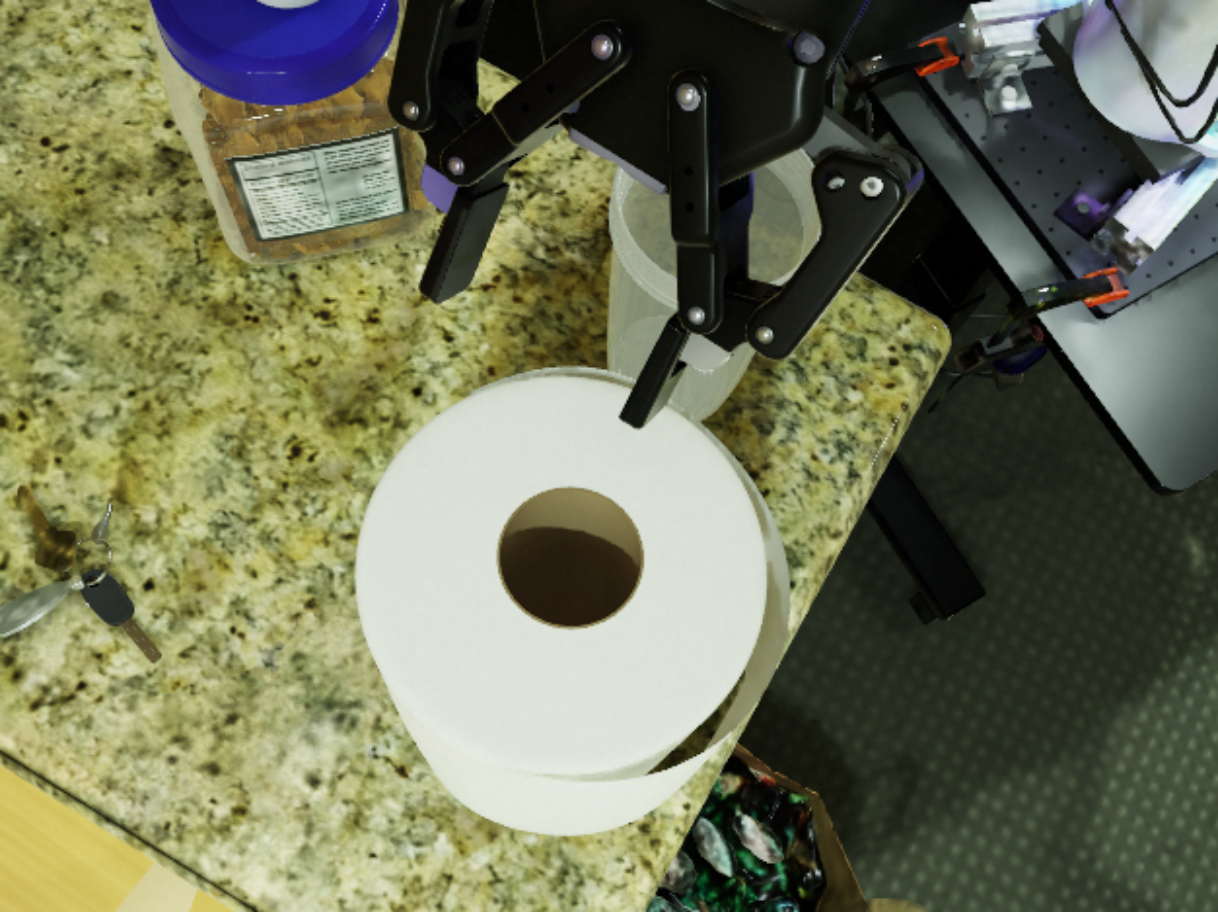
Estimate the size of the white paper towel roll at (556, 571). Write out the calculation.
Actual size ≈ 14.4 cm
Endpoints: (447, 408), (692, 775)
Apparent size = √((692 - 447)² + (775 - 408)²) = 441 px
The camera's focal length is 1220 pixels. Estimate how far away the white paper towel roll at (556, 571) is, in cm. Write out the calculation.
Depth = focal length · actual size / apparent size = 1220 · 14.4 / 441 = 39.8 cm
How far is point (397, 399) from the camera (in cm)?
70.5
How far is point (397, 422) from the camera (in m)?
0.701
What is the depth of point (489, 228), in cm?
36.6
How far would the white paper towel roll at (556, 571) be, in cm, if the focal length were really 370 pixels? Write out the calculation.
Depth = focal length · actual size / apparent size = 370 · 14.4 / 441 = 12.1 cm
